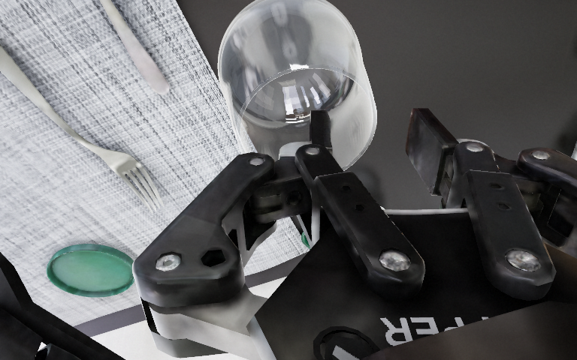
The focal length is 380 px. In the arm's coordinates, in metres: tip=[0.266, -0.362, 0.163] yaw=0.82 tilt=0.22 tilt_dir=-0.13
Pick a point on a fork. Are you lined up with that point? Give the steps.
Fork: at (121, 160)
Going straight down, the gripper lands at: (318, 32)
Offset right in the picture: about -0.160 m
Offset up in the picture: about -0.098 m
Picture right, in the arm's axes = (cos(yaw), sin(yaw)) = (cos(0.82), sin(0.82)) = (0.682, 0.731)
Picture up, in the arm's axes = (-sin(yaw), cos(yaw)) = (-0.731, 0.682)
Move = offset right * picture right + offset up * picture up = -0.160 * (0.682, 0.731) + (-0.098) * (-0.731, 0.682) = (-0.037, -0.184) m
Goal = tip + move = (0.266, -0.362) + (-0.037, -0.184) = (0.229, -0.546) m
Length of the move = sqrt((-0.037)^2 + (-0.184)^2) = 0.188 m
Lined up (within 0.02 m)? 0.188 >= 0.02, so no
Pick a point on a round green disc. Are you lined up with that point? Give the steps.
Round green disc: at (98, 261)
Going straight down, the gripper lands at: (318, 32)
Offset right in the picture: about -0.224 m
Offset up in the picture: about -0.227 m
Picture right, in the arm's axes = (cos(yaw), sin(yaw)) = (cos(0.82), sin(0.82)) = (0.682, 0.731)
Picture up, in the arm's axes = (-sin(yaw), cos(yaw)) = (-0.731, 0.682)
Move = offset right * picture right + offset up * picture up = -0.224 * (0.682, 0.731) + (-0.227) * (-0.731, 0.682) = (0.013, -0.319) m
Goal = tip + move = (0.266, -0.362) + (0.013, -0.319) = (0.279, -0.681) m
Length of the move = sqrt(0.013^2 + (-0.319)^2) = 0.319 m
Lined up (within 0.02 m)? 0.319 >= 0.02, so no
